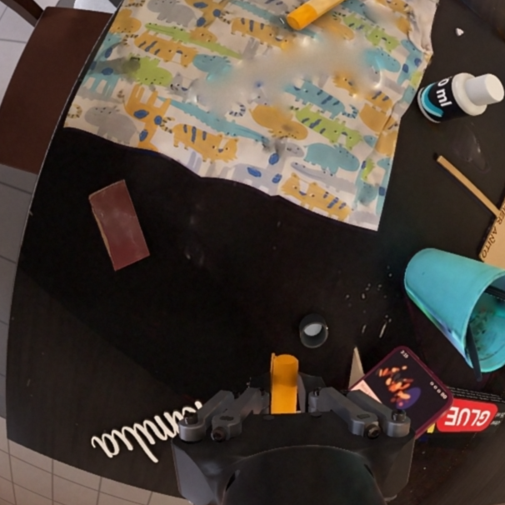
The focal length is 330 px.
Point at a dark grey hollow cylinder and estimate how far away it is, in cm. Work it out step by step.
Pixel: (314, 335)
Edges: (310, 314), (316, 347)
Size in pixels = √((316 - 310)² + (347 - 314)²) = 34 px
True size ≈ 2.9 cm
Depth = focal length · true size / size in pixels = 330 · 2.9 / 34 = 28.1 cm
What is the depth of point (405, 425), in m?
0.108
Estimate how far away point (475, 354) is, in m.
0.194
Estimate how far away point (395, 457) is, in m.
0.099
